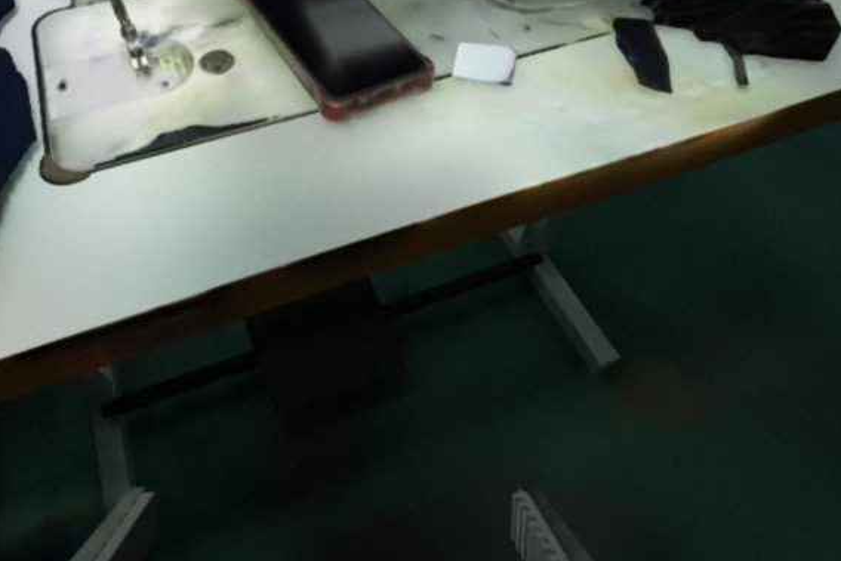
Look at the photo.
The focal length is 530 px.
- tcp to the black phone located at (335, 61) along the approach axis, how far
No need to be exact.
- ~24 cm.
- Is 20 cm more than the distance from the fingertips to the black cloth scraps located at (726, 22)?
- No.
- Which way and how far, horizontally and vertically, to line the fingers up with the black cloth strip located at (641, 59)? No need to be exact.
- Right: 21 cm, then up: 18 cm.
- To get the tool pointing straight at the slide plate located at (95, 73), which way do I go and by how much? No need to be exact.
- Left: 17 cm, then up: 17 cm.
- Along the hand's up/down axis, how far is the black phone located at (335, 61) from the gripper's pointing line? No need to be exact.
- Up: 17 cm.
